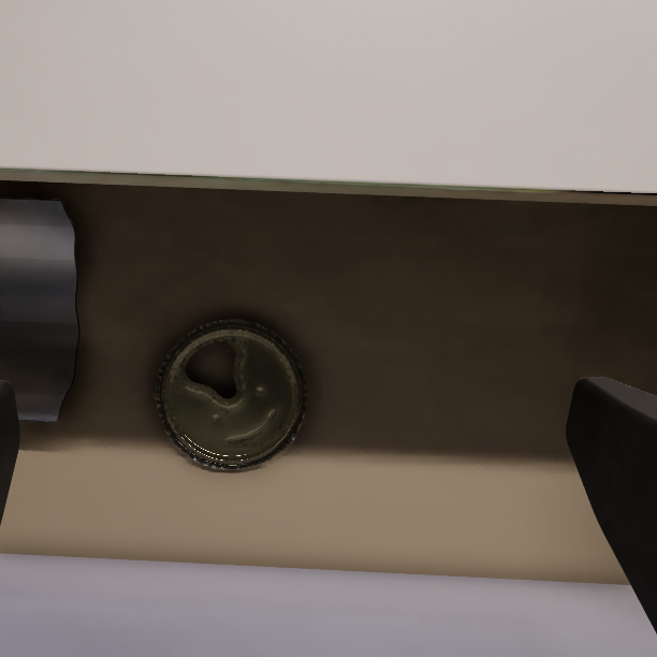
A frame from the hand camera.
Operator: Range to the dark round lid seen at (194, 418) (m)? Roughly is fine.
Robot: Close to 0.27 m.
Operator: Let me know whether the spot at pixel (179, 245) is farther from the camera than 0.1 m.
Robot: yes
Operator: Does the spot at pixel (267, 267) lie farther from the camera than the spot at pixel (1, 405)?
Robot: yes
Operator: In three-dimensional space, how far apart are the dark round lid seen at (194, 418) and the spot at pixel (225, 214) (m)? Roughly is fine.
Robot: 0.07 m
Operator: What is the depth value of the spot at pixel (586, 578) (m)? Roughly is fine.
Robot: That's 0.29 m.
